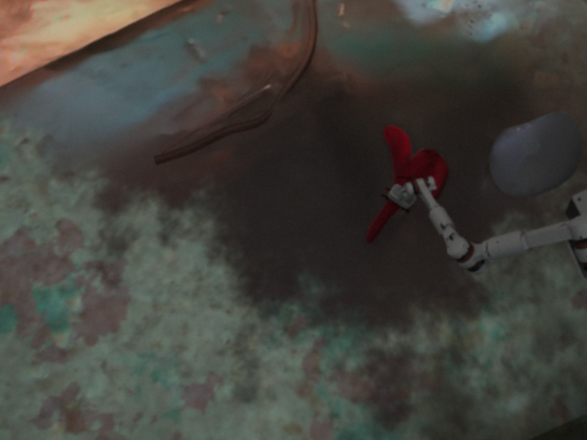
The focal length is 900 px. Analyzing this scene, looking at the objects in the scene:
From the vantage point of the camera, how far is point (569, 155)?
3.179 m

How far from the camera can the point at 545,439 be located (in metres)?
3.072

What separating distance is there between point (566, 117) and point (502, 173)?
1.003 feet

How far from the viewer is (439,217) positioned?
2.766 metres

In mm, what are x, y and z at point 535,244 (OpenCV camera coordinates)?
(680, 68, 2520)

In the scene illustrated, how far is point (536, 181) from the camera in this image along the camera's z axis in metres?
3.178

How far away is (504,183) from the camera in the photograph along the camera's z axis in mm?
3209

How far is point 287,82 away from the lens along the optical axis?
3470 mm

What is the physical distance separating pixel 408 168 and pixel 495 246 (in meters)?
0.746

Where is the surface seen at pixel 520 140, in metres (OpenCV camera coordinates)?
(0.811, -0.283, 3.211)

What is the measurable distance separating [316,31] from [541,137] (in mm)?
968

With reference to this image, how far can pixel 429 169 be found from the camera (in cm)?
330.4

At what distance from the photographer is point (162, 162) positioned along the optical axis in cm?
350.2
